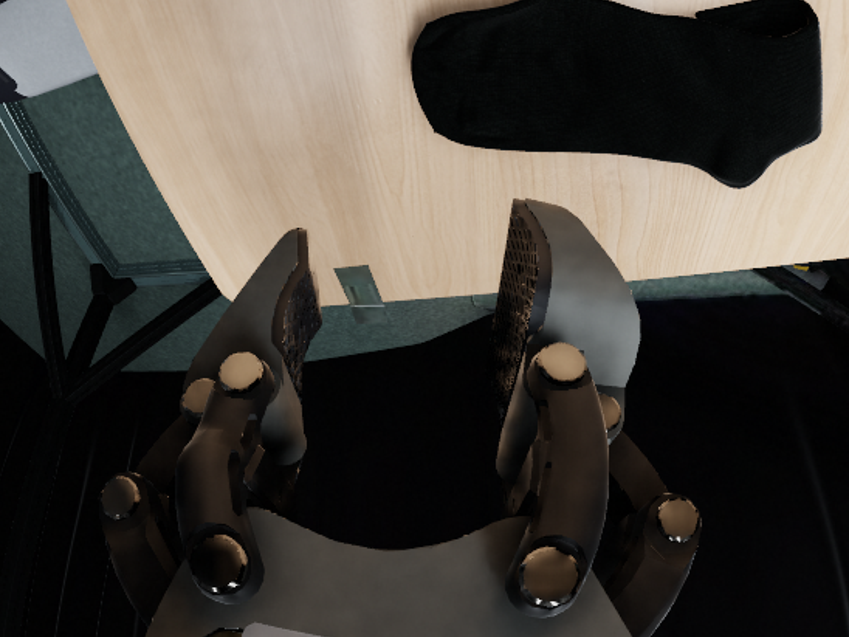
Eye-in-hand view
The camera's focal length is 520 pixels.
Measured against the claw, the black sock located at (589,92) lies right.
From the fingertips, the distance to the spot at (476,27) comes to 9.9 cm.
The distance separating the spot at (626,135) from the fingertips is 14.6 cm.
Along where the gripper points, the separation between its tips and the black sock located at (589,92) is 10.4 cm.
Along the gripper's pointing direction, the spot at (395,293) lies ahead of the fingertips by 10.9 cm.
